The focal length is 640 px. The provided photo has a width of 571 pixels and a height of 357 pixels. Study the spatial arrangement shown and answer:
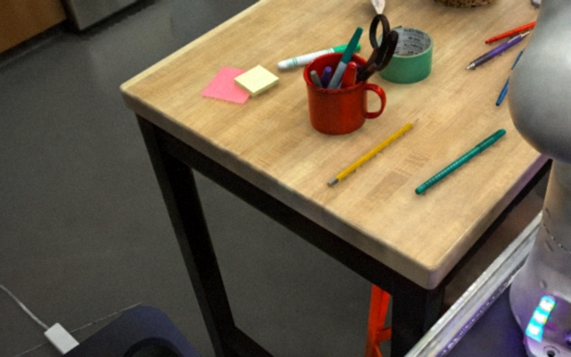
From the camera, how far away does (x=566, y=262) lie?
2.061 feet

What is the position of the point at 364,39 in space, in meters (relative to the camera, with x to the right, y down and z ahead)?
(0.130, -0.229, 1.054)

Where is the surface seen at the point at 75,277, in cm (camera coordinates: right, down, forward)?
(-66.7, 31.3, 202.8)

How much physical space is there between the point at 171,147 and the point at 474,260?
534 mm

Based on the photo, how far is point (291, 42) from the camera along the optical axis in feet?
3.510

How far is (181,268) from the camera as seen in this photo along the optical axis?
2010mm

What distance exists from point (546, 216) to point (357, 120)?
0.308 meters

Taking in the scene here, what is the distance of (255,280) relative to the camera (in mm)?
1944

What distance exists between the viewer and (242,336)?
1449 millimetres

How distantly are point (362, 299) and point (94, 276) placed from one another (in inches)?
33.37

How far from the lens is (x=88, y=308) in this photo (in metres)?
1.932

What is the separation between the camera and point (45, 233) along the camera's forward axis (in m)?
2.183

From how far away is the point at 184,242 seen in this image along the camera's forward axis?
1.259m

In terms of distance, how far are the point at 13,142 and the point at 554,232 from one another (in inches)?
93.96

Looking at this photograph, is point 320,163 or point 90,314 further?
point 90,314

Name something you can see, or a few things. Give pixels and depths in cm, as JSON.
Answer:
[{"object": "yellow pencil", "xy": [381, 145], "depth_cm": 85.1}, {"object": "dark handled scissors", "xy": [369, 69], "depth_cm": 81.0}, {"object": "red writing utensil", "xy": [518, 29], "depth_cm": 101.6}, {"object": "pink sticky note", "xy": [220, 90], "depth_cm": 98.5}]

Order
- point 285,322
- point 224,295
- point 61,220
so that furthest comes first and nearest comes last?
1. point 61,220
2. point 285,322
3. point 224,295

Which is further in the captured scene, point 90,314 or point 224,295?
point 90,314
